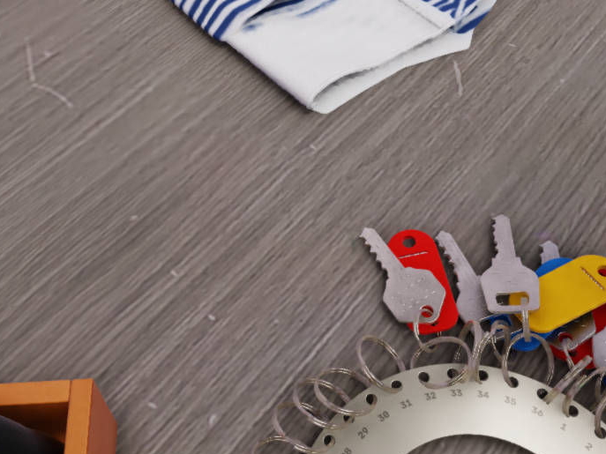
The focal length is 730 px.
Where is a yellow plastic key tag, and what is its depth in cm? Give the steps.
Location: (562, 289)
Endpoints: (559, 267), (583, 314)
Apparent span = √((583 − 559)² + (314 − 267)²) = 53 px
Real span ≈ 2.3 cm
Distance from the camera = focal length × real span / apparent span = 730 × 2.3 / 53 = 31.7 cm
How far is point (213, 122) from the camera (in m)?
0.380
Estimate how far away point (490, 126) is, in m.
0.375
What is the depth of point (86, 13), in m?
0.433
